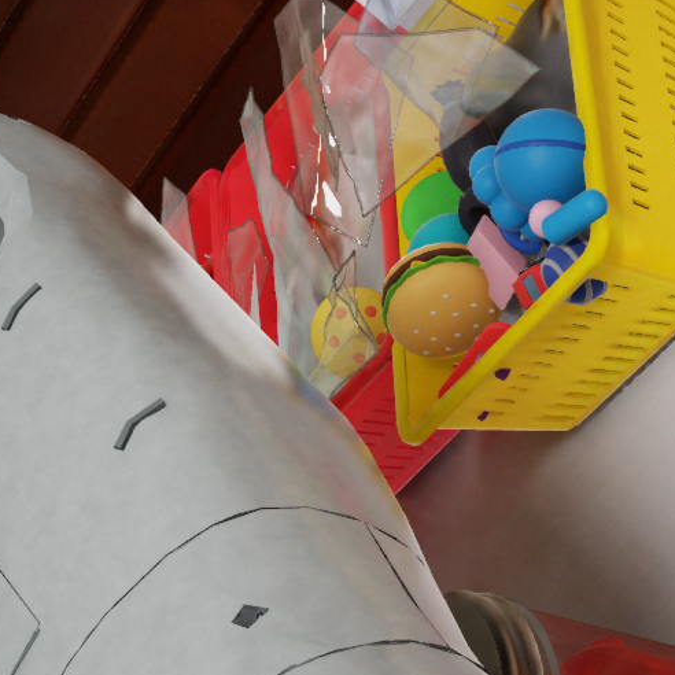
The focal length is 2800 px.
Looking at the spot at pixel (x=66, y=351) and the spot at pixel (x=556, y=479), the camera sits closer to the spot at pixel (x=66, y=351).
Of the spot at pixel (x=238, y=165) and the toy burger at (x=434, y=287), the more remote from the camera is the spot at pixel (x=238, y=165).
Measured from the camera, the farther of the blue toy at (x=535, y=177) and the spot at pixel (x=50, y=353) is the blue toy at (x=535, y=177).
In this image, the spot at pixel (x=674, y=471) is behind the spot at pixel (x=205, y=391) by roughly 29.1 cm.
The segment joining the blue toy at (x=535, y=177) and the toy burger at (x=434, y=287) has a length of 6.0 cm.
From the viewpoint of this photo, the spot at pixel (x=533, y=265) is 81.6 cm away.
